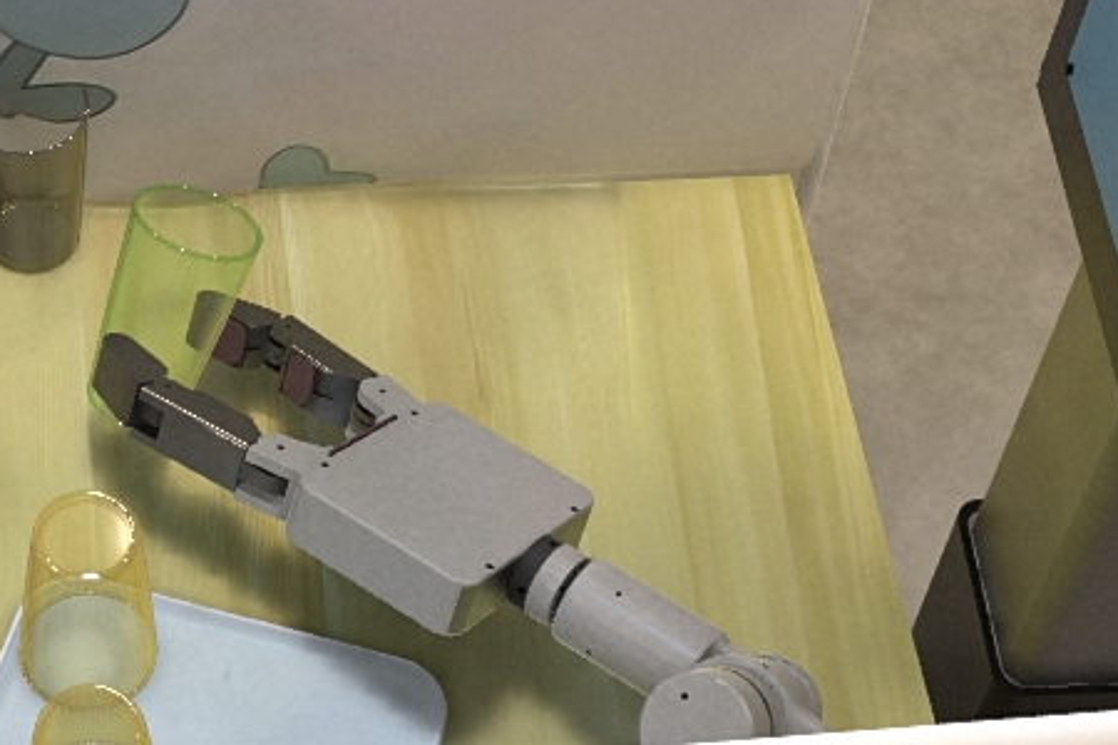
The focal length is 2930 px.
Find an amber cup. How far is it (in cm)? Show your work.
Position in the image: (70, 599)
Opposite edges: (24, 595), (151, 592)
Size in the image = sqrt((151 - 24)**2 + (595 - 592)**2) = 127 px
Physical size ~ 7.2 cm
Depth = focal length * physical size / size in the image = 2930 * 7.2 / 127 = 166.1 cm
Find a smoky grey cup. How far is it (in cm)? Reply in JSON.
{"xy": [33, 219], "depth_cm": 188.2}
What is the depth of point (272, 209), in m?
1.991
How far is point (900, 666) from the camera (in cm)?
182.5
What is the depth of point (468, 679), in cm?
178.9
